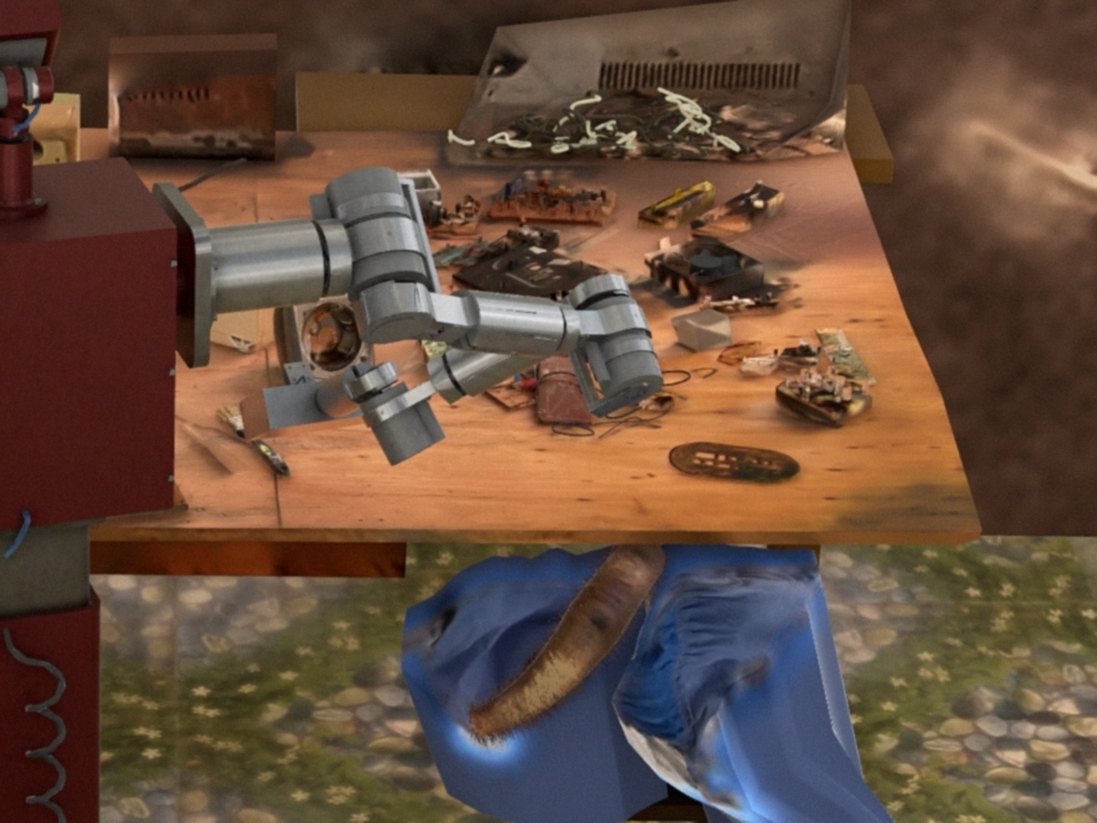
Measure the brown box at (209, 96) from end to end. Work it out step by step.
Physical span ≈ 21.6 cm
Opposite edges: (109, 95), (276, 97)
Span in pixels = √((276 − 109)² + (97 − 95)²) = 167 px
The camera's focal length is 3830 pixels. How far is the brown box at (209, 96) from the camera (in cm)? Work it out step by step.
Depth = focal length × physical span / span in pixels = 3830 × 21.6 / 167 = 495.4 cm
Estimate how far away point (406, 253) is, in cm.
363.9
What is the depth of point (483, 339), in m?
3.70
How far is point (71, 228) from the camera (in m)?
3.46
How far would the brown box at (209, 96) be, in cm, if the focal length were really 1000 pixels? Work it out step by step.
Depth = focal length × physical span / span in pixels = 1000 × 21.6 / 167 = 129.3 cm
